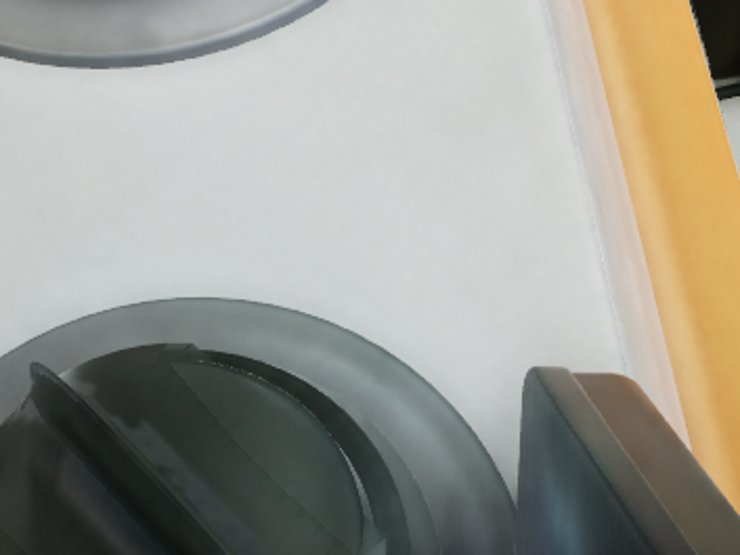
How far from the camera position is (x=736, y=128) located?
86.5 cm

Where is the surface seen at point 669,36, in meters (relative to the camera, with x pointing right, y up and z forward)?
(0.028, 0.023, 0.177)

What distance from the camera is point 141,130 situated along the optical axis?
15.5 centimetres

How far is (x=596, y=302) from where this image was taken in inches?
5.76

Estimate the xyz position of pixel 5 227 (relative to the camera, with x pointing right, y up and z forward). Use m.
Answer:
(-0.030, 0.004, 0.150)

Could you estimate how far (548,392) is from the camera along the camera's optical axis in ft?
0.39

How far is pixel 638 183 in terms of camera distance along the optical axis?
0.553ft

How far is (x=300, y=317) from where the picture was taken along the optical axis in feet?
0.47

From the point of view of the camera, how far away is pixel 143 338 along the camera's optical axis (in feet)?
0.47

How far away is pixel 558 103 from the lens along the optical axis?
0.16m

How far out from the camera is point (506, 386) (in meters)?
0.14

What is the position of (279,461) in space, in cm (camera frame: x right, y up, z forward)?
(-0.6, -1.2, 12.5)

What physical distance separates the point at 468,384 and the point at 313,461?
2.1 centimetres
